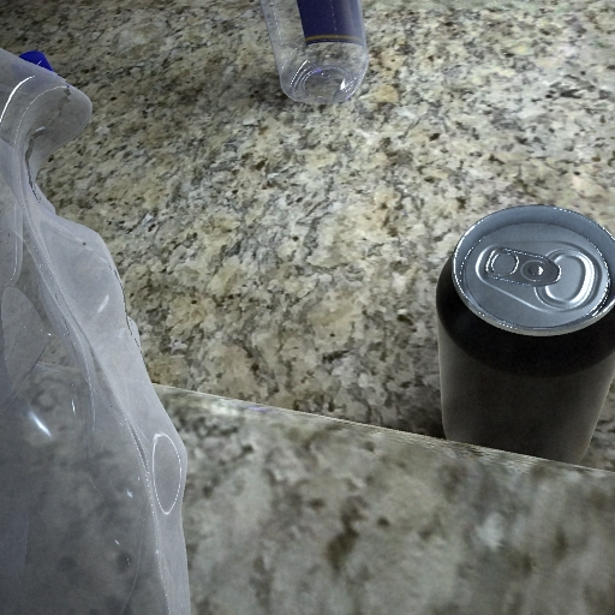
viewer distance to pixel [448, 206]: 40.5 cm
camera-to-pixel [185, 532] distance: 18.9 cm
pixel [478, 29] distance to camera: 50.8 cm
pixel [73, 28] depth: 63.6 cm
spatial distance pixel [478, 29] to pixel [400, 263]: 24.0 cm
lens-to-pixel [565, 220] distance: 22.8 cm
real distance pixel [448, 206] to pixel [565, 220]: 18.0 cm
